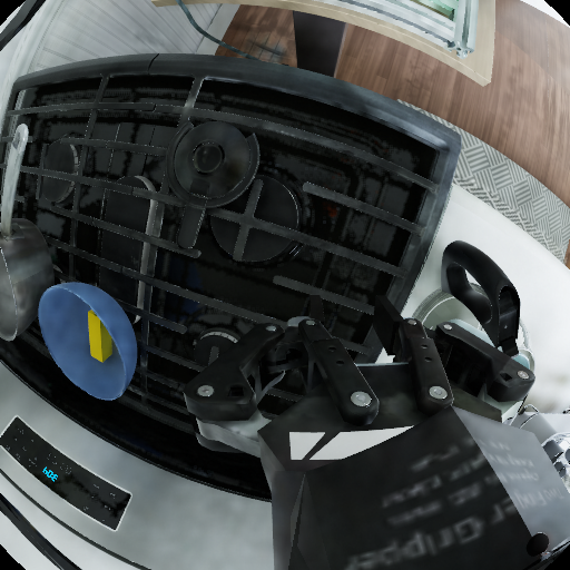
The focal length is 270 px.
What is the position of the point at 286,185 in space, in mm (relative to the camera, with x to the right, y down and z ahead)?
(2, -119, 301)

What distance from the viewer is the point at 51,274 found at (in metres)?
0.292

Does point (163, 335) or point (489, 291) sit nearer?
point (489, 291)

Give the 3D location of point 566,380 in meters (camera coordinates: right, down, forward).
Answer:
(0.665, 0.225, 0.342)

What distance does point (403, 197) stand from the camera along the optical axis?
0.279 m

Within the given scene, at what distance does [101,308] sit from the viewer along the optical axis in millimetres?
247

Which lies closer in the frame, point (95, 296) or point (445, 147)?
point (445, 147)

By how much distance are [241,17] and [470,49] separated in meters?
1.307

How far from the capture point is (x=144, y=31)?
0.485 m

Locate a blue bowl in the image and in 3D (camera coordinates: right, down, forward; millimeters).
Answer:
(78,363), at (-319, 121, 310)

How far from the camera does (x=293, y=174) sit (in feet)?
1.000

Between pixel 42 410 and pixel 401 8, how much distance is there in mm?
840

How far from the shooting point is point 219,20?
0.778 meters

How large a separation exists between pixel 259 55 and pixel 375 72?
21.88 inches

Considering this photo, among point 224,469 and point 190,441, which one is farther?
point 190,441

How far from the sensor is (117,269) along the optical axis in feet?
0.971

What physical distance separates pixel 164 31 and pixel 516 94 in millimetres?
1785

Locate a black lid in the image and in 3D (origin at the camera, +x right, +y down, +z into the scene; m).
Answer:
(228, 159), at (-0.056, -0.124, 0.239)

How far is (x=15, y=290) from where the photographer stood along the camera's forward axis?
21.4 centimetres
